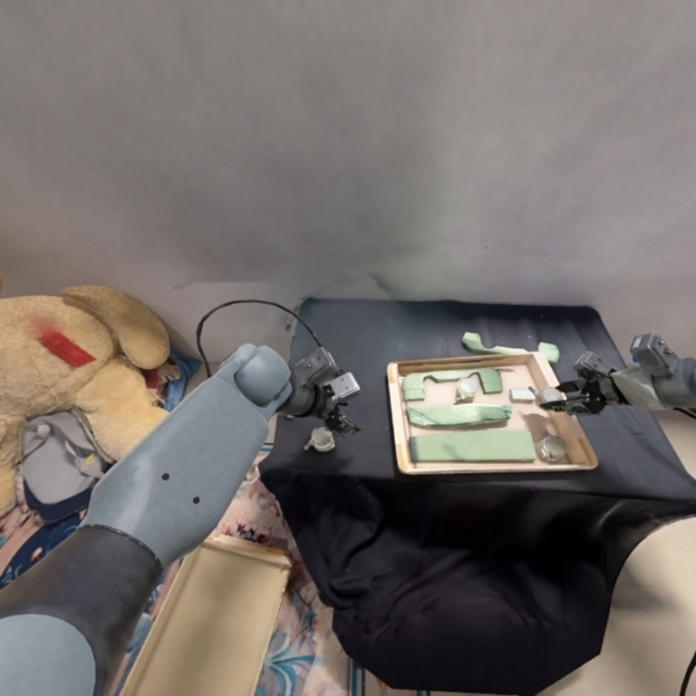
Operator: Which of the two, the grey bag near <68, 445> or the point at <506, 613>, is further from the camera? Answer in a sentence.
Robot: Comparing the grey bag near <68, 445> with the point at <506, 613>, the object at greater depth is the grey bag near <68, 445>.
Operator: How far is it from the long green bar near <520, 444> over to the grey bag near <68, 445> in centimeters? No need to be exact. Answer in a sentence.
Robot: As the crow flies, the long green bar near <520, 444> to the grey bag near <68, 445> is 133 cm.
Operator: What's the camera's distance to the point at <470, 448> in centimeters? No need to be exact. Answer in a sentence.
Robot: Measured from the camera, the point at <470, 448> is 71 cm away.
Operator: Along the viewing direction, how far away is the long green strip near <444, 419> in centimeters? No need to be exact. Answer in a sentence.
Robot: From where the picture was taken, the long green strip near <444, 419> is about 75 cm away.
Operator: How far away does the long green bar near <520, 444> sit from the point where this was shot in centimeters? No need to be exact. Answer in a sentence.
Robot: From the viewpoint of this photo, the long green bar near <520, 444> is 71 cm away.
Operator: What's the length of the vector from the point at <449, 654> to the long green strip near <444, 419> in centimeters? No need to be exact. Answer in a sentence.
Robot: The distance separating the point at <449, 654> and the long green strip near <444, 419> is roughly 49 cm.
Operator: Which is at less depth: the point at <281, 190> or the point at <78, 277>? Answer in a sentence.
Robot: Between the point at <78, 277> and the point at <281, 190>, the nearer to the camera turns out to be the point at <281, 190>.
Operator: Any idea how far the point at <506, 613> is from the point at <470, 448> in centimeters? No need to be exact. Answer in a sentence.
Robot: The point at <506, 613> and the point at <470, 448> are 38 cm apart.
